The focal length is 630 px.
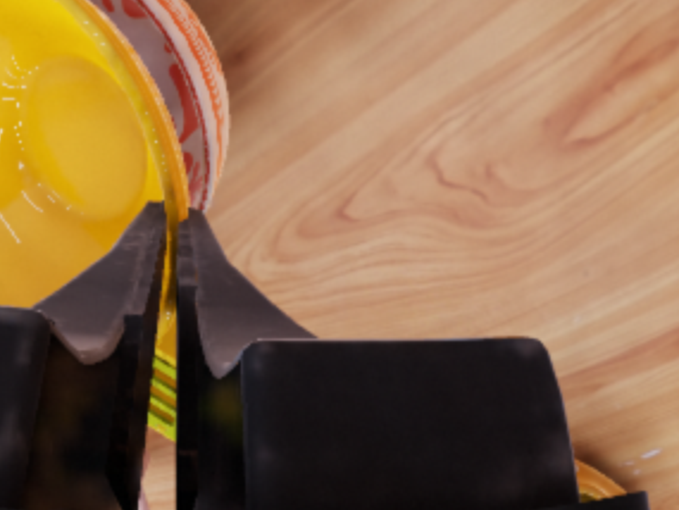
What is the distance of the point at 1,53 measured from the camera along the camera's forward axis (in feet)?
0.54

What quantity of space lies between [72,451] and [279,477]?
21 millimetres

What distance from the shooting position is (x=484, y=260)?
0.22 metres

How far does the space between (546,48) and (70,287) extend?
0.485ft

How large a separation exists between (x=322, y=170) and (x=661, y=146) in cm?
11.5

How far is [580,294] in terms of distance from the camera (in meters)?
0.21

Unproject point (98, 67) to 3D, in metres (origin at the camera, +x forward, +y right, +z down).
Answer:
(0.164, -0.068, -0.053)

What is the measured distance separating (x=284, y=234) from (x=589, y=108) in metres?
0.12

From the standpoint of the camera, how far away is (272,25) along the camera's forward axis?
195 mm

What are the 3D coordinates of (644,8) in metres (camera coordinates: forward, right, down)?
(0.156, 0.090, -0.065)

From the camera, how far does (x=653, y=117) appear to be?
17.3 cm

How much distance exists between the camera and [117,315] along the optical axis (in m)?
0.08

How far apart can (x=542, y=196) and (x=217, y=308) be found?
14.3 cm

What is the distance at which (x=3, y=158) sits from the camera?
0.19 m

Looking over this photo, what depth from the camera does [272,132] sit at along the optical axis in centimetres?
21.9

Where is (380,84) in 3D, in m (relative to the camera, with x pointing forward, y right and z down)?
(0.196, 0.014, -0.054)

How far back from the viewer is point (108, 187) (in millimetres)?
184
